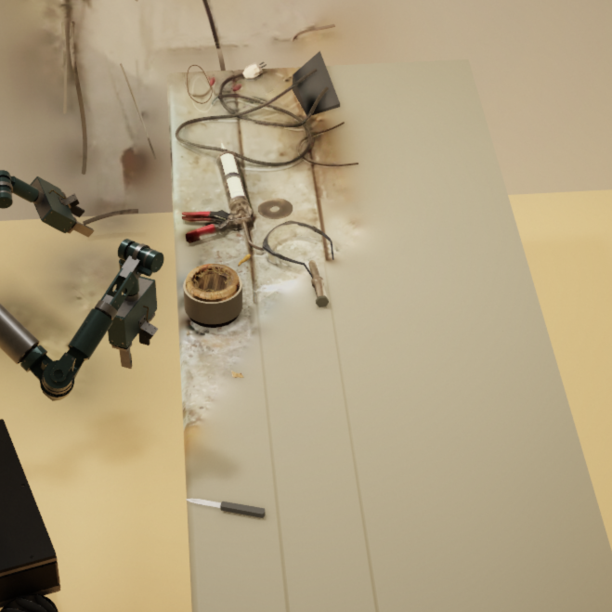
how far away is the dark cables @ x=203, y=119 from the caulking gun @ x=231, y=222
around 0.53 m
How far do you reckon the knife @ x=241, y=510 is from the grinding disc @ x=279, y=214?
around 1.09 m
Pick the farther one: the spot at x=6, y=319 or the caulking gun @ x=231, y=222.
the caulking gun @ x=231, y=222
